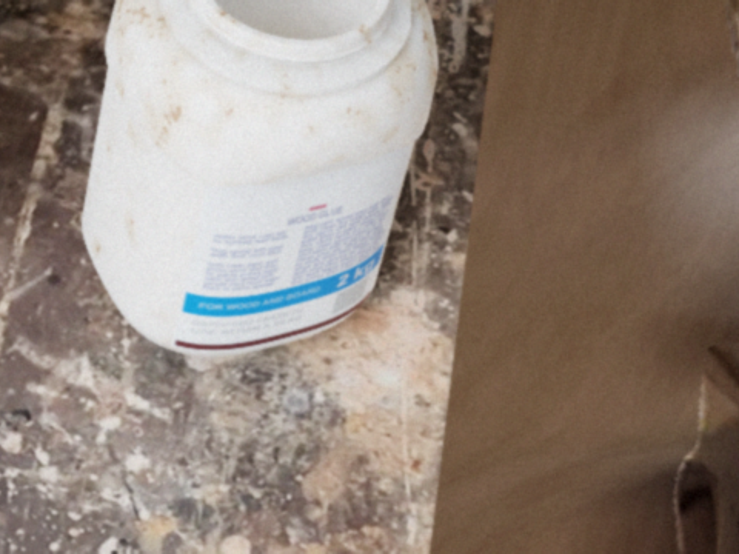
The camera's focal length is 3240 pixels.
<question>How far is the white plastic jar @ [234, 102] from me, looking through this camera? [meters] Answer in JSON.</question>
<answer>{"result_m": 1.27}</answer>
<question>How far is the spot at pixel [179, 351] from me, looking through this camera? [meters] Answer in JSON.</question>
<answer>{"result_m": 1.38}</answer>
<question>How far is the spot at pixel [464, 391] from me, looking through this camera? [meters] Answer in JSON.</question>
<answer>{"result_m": 2.19}</answer>
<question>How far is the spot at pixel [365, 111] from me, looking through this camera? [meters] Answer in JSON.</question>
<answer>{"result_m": 1.28}</answer>
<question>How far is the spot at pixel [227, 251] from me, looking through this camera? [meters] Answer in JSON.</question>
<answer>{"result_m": 1.33}</answer>
